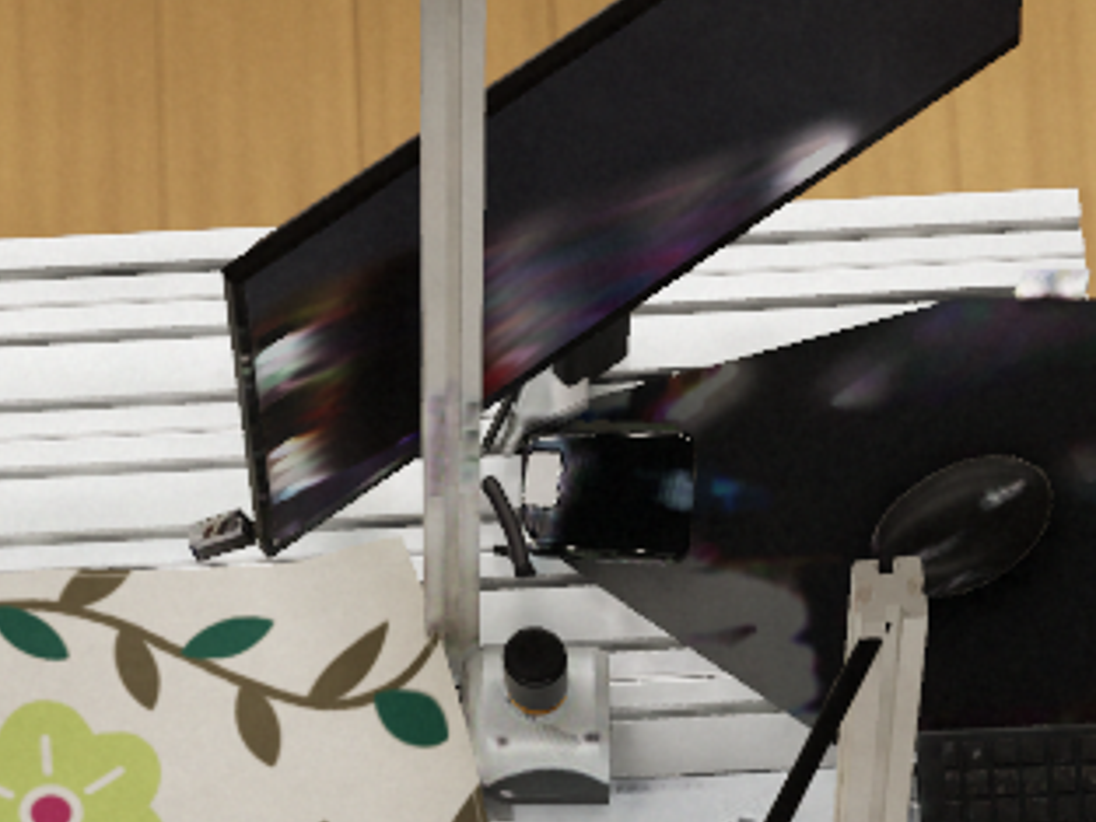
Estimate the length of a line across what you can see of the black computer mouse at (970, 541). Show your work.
Actual size: about 6.5 cm
Edge pixels: (936, 472), (990, 580)
Size in the image = sqrt((990 - 936)^2 + (580 - 472)^2) = 121 px
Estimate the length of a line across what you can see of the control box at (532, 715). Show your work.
Actual size: about 7.6 cm
Edge pixels: (463, 715), (609, 715)
Size in the image = 609 - 463 = 146 px
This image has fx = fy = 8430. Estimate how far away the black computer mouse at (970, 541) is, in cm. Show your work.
Distance = focal length * actual size / size in the image = 8430 * 6.5 / 121 = 452.9 cm
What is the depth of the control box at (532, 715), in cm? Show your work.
Distance = focal length * actual size / size in the image = 8430 * 7.6 / 146 = 438.8 cm
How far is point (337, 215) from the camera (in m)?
4.101
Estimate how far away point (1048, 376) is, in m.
4.548
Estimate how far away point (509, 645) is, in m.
4.362
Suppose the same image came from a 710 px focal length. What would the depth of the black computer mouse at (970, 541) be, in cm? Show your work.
Distance = focal length * actual size / size in the image = 710 * 6.5 / 121 = 38.1 cm
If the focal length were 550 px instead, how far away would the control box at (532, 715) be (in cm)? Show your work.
Distance = focal length * actual size / size in the image = 550 * 7.6 / 146 = 28.6 cm
